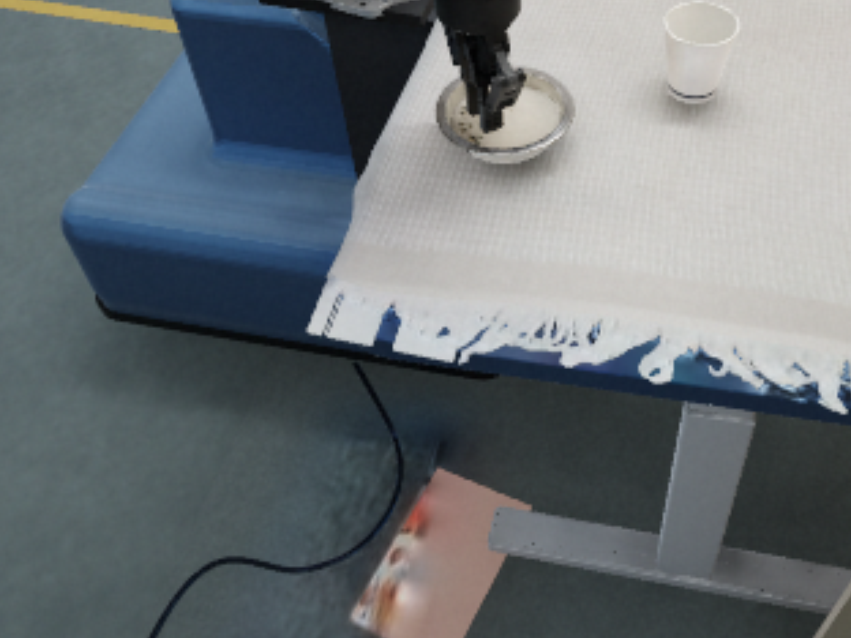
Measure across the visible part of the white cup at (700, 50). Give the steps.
Physical size ≈ 10.5 cm
Edge pixels: (700, 0), (700, 103)
Apparent size = 103 − 0 = 103 px
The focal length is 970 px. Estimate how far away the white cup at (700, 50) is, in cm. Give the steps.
Distance from the camera = focal length × physical size ÷ apparent size = 970 × 10.5 ÷ 103 = 98.9 cm
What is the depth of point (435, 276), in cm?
84.8
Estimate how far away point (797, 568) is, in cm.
139.8
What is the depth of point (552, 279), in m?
0.845
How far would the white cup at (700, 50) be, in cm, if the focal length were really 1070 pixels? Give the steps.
Distance from the camera = focal length × physical size ÷ apparent size = 1070 × 10.5 ÷ 103 = 109.1 cm
